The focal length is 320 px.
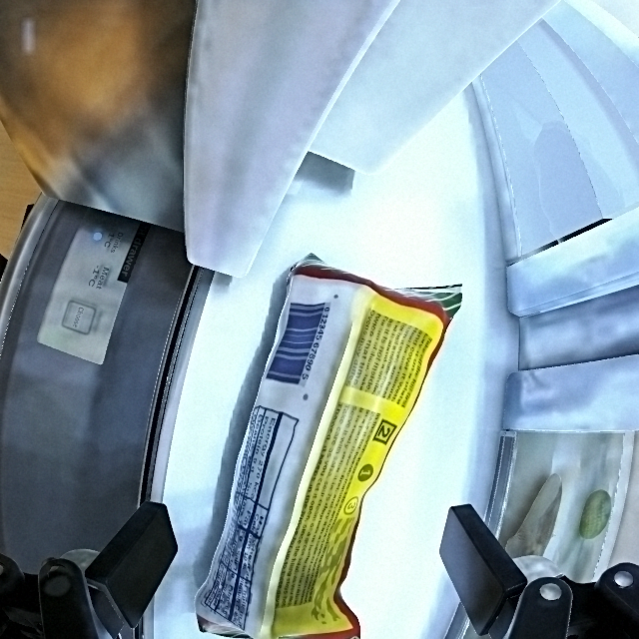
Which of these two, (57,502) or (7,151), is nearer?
(57,502)

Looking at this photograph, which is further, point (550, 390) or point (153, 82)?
point (550, 390)

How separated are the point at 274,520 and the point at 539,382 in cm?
17.1

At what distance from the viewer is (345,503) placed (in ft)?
0.30

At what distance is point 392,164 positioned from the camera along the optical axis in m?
0.19

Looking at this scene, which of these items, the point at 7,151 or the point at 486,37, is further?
the point at 7,151

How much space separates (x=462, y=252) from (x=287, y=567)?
0.20 m

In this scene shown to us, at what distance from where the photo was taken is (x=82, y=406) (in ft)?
0.44

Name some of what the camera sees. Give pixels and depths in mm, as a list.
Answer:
- plastic package (360, 377): 99 mm

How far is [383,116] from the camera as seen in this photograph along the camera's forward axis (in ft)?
0.35

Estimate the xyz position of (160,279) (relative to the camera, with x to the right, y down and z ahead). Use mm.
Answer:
(-91, -23, 164)

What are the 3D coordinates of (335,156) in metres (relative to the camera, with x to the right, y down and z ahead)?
(0.008, -0.076, 0.134)

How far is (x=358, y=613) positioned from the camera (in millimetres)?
120

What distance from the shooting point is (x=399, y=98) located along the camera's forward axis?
0.10m

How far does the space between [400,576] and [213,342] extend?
16.3 cm

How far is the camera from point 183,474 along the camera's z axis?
0.11m

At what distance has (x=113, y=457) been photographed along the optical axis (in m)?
0.13

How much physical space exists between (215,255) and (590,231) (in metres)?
0.21
